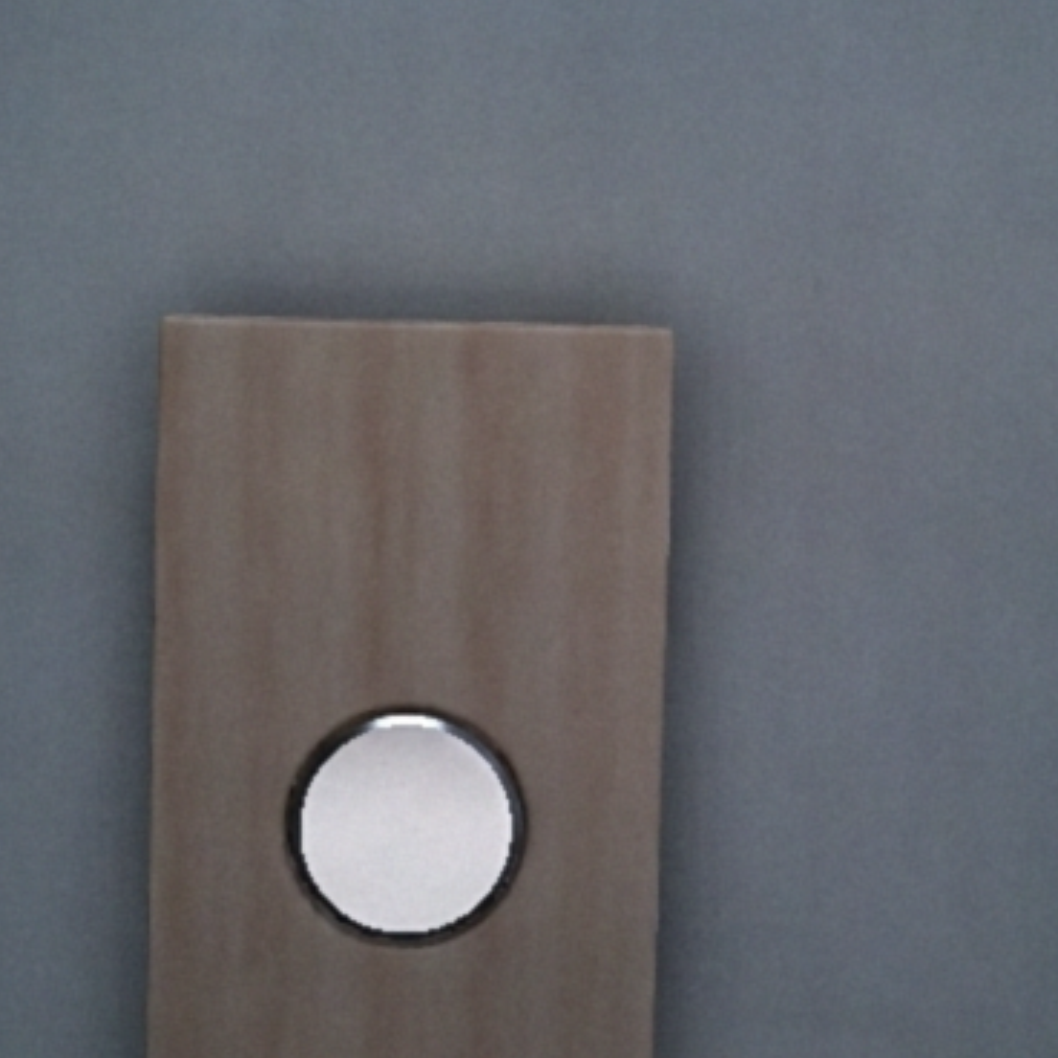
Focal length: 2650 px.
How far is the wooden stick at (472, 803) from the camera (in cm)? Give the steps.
Actual size ≈ 1.7 cm
Endpoints: (149, 797), (660, 808)
Size in the image = sqrt((660 - 149)^2 + (808 - 797)^2) = 511 px
Distance from the camera = focal length * actual size / size in the image = 2650 * 1.7 / 511 = 8.8 cm
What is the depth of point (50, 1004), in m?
0.098
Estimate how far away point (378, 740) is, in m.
0.090
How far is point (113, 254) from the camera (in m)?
0.096
